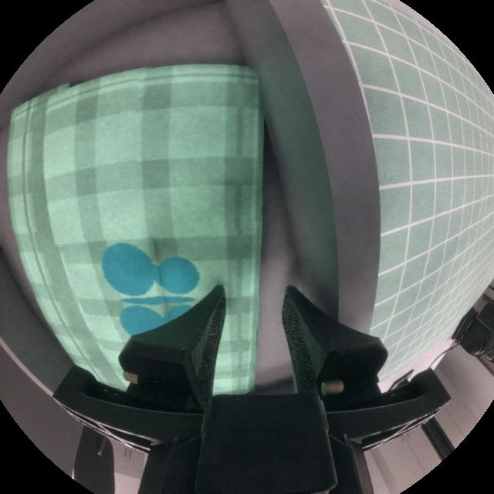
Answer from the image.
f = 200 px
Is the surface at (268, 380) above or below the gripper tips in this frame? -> below
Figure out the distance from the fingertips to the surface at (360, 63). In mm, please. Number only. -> 184
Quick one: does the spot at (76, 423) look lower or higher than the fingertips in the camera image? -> lower
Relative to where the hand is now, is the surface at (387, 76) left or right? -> right
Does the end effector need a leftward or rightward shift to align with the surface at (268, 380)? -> right
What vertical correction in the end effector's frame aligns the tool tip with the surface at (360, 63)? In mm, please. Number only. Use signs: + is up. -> 165
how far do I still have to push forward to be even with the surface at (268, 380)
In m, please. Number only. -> 0.019
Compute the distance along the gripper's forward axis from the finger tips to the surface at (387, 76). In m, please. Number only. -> 0.030
